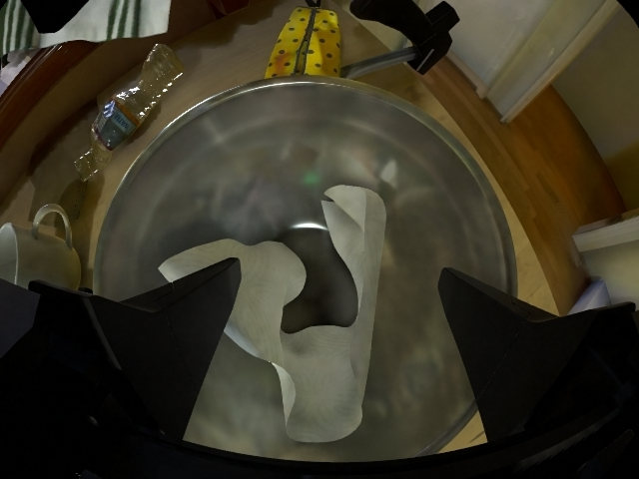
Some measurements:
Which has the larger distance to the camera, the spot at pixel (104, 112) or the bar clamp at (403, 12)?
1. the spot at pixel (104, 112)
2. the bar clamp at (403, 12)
1
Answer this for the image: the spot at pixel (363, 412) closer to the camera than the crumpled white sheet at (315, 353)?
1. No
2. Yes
2
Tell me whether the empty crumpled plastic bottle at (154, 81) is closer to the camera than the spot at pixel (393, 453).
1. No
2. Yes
1
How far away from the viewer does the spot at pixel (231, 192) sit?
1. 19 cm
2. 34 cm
1
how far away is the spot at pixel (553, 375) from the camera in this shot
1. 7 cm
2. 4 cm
2
